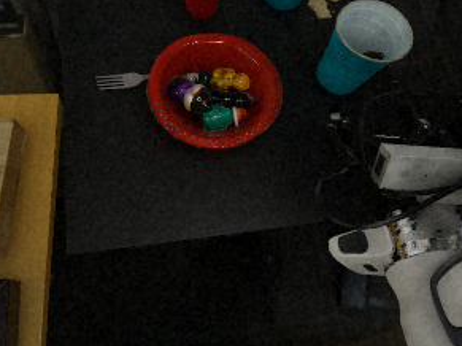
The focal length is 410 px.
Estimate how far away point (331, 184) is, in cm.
55.4
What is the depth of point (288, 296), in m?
1.17
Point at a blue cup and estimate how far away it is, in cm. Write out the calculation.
Location: (348, 69)
Endpoints: (338, 15), (376, 71)
Size in pixels = √((376 - 338)² + (71 - 15)²) = 68 px
Actual size ≈ 8.8 cm
Depth = focal length · actual size / size in pixels = 410 · 8.8 / 68 = 53.1 cm
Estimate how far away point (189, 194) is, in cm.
53.8
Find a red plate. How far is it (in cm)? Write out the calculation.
Location: (199, 46)
Endpoints: (147, 91), (282, 91)
Size in pixels = 282 - 147 = 135 px
Actual size ≈ 18.1 cm
Depth = focal length · actual size / size in pixels = 410 · 18.1 / 135 = 55.0 cm
